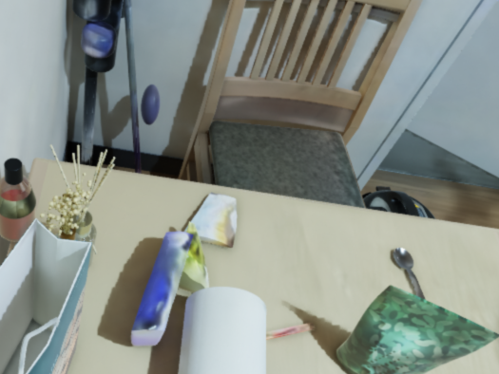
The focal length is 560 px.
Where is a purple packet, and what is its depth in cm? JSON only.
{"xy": [152, 304], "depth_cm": 72.4}
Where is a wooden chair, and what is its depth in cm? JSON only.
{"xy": [325, 172], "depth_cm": 155.8}
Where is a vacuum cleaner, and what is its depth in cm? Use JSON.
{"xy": [105, 18], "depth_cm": 130.8}
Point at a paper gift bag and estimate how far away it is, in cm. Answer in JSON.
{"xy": [43, 298], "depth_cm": 69.0}
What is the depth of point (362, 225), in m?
1.00
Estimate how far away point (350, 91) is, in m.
1.58
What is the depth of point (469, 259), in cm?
100.1
